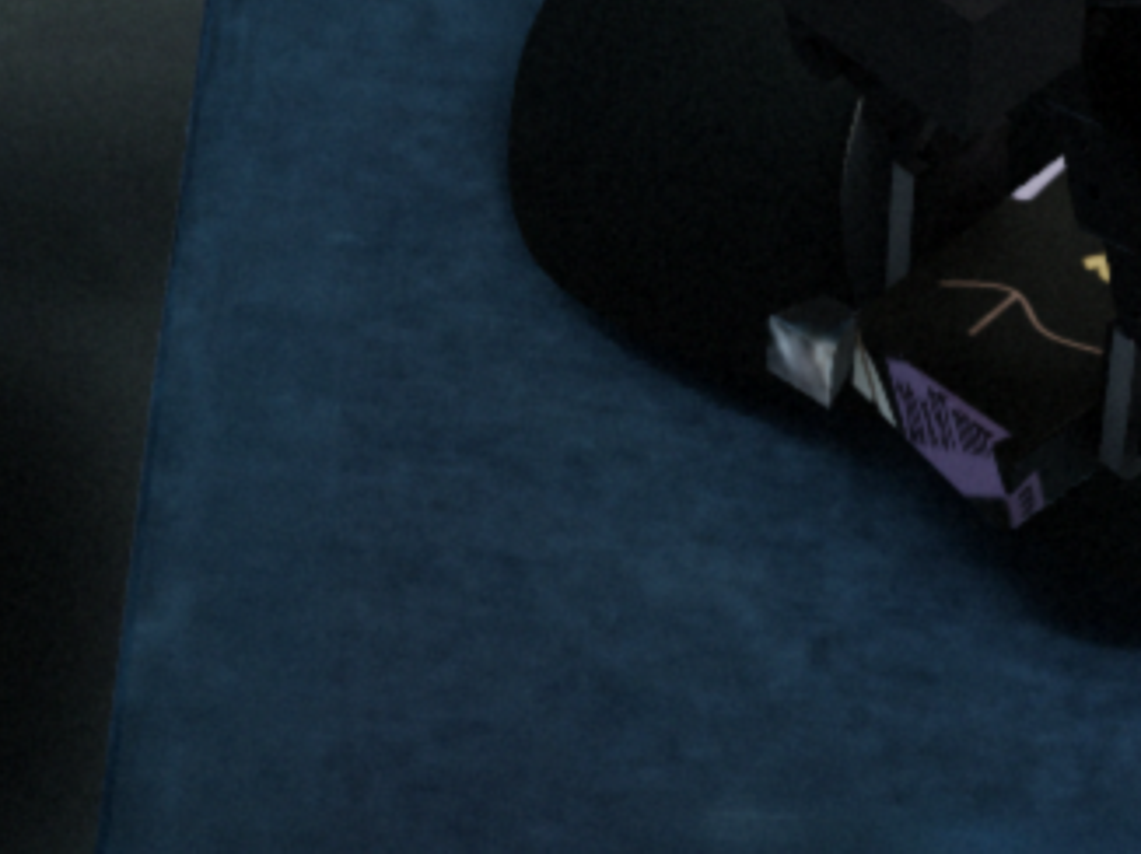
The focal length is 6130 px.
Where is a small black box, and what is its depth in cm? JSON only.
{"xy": [1027, 313], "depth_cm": 106.0}
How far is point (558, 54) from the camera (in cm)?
134.7
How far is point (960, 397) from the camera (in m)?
1.046
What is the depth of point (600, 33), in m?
1.349
